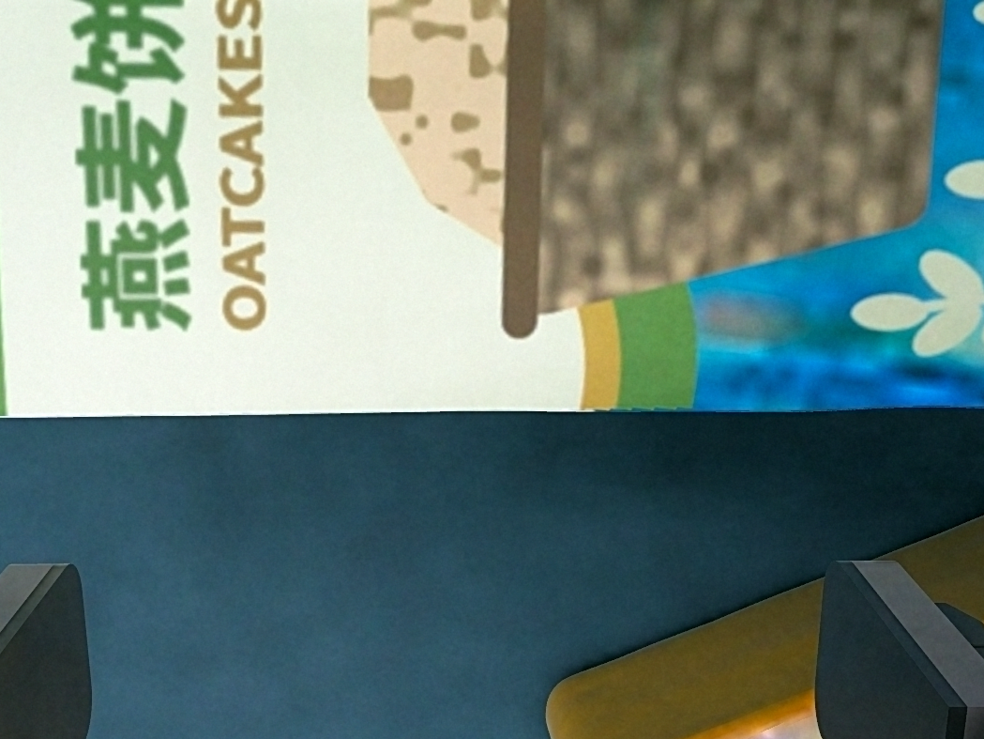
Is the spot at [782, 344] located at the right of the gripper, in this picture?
Yep.

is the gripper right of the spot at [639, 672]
Nope.

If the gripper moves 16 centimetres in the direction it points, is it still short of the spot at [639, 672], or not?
Nope.

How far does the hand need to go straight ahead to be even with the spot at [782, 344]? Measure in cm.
Approx. 3.8 centimetres.

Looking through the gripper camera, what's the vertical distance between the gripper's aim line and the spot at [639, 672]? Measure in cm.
Down: 4.1 centimetres.

